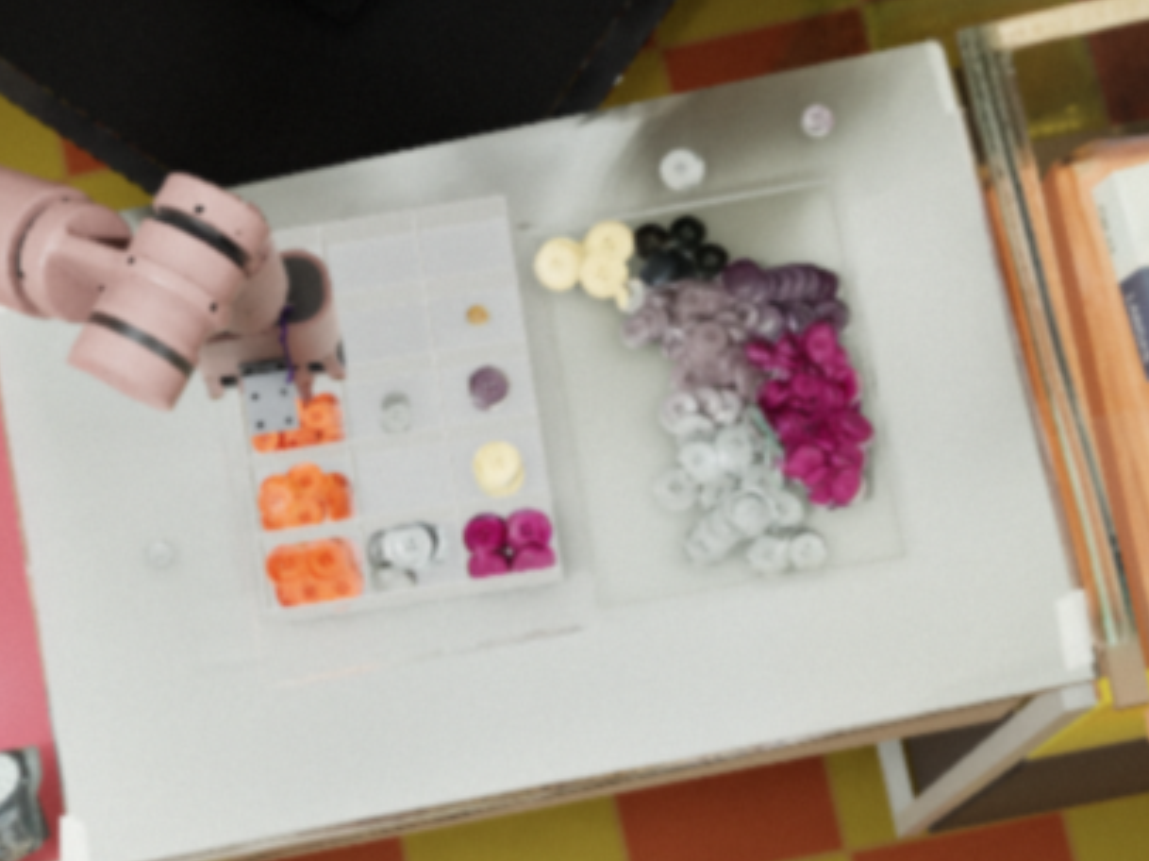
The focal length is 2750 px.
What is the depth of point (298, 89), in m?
2.487
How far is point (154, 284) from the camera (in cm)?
127.7
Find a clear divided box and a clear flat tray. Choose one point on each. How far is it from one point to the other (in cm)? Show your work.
Clear divided box: at (425, 468), depth ~ 169.5 cm
Clear flat tray: at (607, 491), depth ~ 168.1 cm
Offset in the image plane ~ 11.1 cm
Depth offset = 169.5 - 168.1 = 1.4 cm
Total distance = sqrt(offset in the image plane**2 + depth offset**2) = sqrt(11.1**2 + 1.4**2) = 11.2 cm
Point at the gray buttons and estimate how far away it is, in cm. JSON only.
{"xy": [420, 539], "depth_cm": 166.5}
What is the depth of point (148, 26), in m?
2.513
